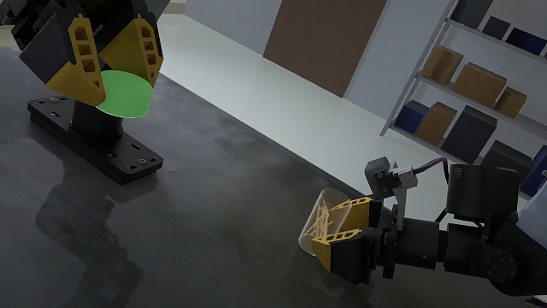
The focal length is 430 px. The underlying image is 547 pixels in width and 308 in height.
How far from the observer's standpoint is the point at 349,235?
50.1 cm

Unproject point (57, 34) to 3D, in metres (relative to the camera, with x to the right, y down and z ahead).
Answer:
(-0.154, -0.085, 0.306)

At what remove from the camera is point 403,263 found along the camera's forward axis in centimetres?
51.2

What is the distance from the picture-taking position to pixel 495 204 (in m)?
0.461

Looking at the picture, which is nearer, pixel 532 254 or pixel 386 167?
pixel 532 254

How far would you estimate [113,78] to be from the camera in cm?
35.3

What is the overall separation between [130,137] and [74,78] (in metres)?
0.296

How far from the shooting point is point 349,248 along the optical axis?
1.580 feet

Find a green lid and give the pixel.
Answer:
(135, 102)

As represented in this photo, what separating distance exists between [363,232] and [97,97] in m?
0.312

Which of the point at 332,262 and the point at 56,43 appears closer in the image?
the point at 56,43

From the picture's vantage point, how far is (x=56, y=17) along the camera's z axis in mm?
302

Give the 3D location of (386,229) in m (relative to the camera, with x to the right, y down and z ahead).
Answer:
(0.129, 0.086, 0.489)

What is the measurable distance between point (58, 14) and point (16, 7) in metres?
0.041

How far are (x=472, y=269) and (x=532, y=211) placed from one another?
85mm

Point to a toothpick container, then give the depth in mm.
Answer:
[333, 202], 566 mm

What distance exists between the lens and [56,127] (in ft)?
1.875

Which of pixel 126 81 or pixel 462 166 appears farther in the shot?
pixel 462 166

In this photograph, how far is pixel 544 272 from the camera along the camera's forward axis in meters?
0.393
